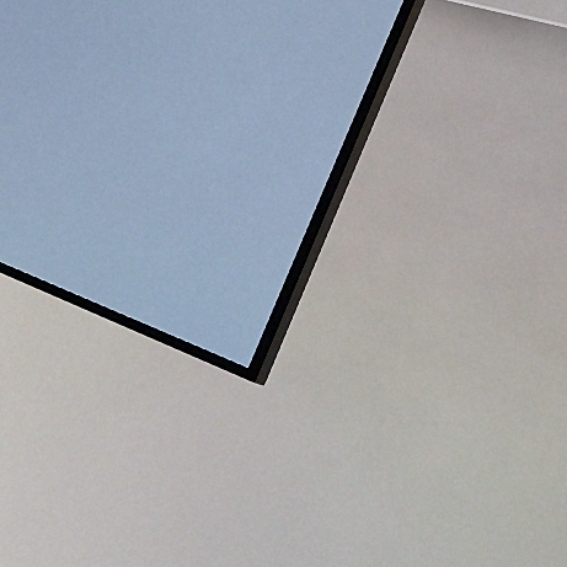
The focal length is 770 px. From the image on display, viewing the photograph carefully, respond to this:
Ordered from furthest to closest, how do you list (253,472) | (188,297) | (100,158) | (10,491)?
(10,491) > (253,472) > (100,158) > (188,297)

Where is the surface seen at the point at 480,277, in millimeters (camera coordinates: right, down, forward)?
(306, -10, 1198)

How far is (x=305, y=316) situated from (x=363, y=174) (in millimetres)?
258

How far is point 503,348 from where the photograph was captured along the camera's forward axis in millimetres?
1167

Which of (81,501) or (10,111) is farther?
(81,501)

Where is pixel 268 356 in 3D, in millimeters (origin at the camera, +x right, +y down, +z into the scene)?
(-9, 44, 473)

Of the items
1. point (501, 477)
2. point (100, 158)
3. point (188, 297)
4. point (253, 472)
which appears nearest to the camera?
point (188, 297)

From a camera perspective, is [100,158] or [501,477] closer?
[100,158]

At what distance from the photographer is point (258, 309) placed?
472 millimetres

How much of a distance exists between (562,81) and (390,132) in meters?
0.28

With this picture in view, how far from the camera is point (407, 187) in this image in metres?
1.26

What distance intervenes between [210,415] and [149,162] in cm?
79.5

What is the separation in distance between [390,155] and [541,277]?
0.31 m

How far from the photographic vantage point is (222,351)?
0.47 metres

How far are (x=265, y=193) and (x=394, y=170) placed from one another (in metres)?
0.82

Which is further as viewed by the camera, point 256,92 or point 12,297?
point 12,297

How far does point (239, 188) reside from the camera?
49.3 centimetres

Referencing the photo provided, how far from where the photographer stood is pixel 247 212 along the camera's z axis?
1.602 feet

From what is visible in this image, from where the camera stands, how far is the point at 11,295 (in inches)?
54.69

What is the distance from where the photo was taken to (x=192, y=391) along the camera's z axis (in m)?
1.27

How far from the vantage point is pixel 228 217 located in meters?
0.49

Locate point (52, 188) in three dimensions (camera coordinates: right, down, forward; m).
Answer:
(-0.160, -0.066, 0.527)

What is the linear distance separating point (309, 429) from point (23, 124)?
78.1 cm
